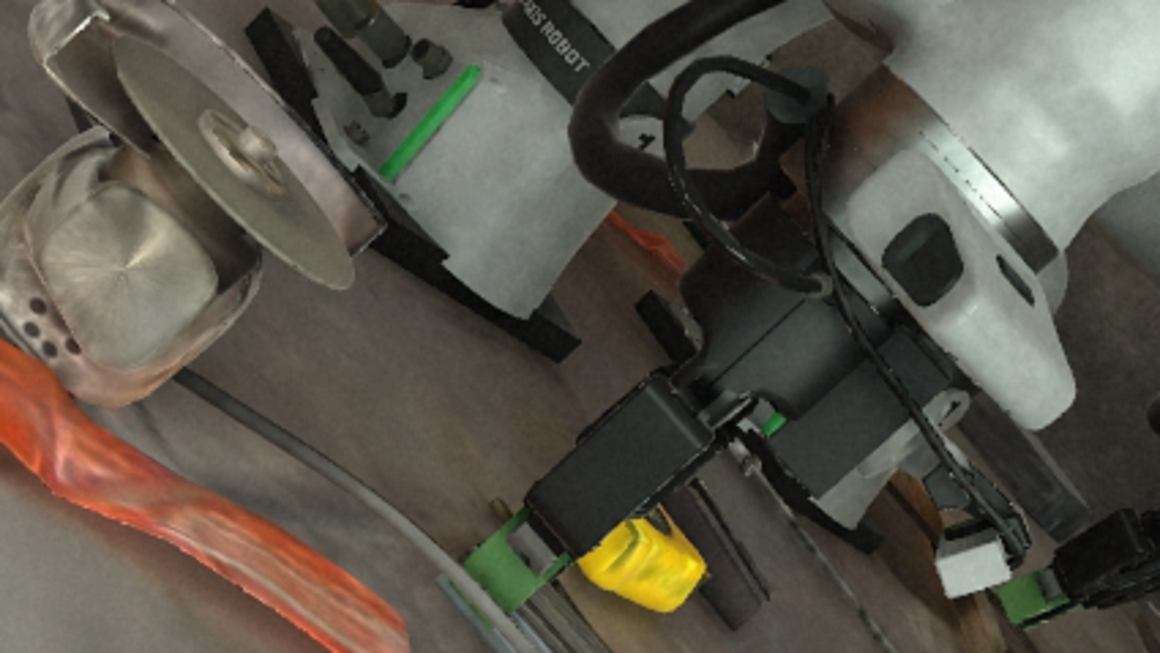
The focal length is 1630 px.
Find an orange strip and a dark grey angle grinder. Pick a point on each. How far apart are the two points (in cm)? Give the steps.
Orange strip: at (39, 403), depth ~ 43.7 cm
Dark grey angle grinder: at (94, 244), depth ~ 39.8 cm
Offset across the image ~ 4.9 cm
Depth offset = 43.7 - 39.8 = 3.9 cm
Distance = sqrt(offset across the image**2 + depth offset**2) = sqrt(4.9**2 + 3.9**2) = 6.3 cm
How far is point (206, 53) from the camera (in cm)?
46.6
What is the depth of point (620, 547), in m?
0.68
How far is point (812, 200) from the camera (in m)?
0.52
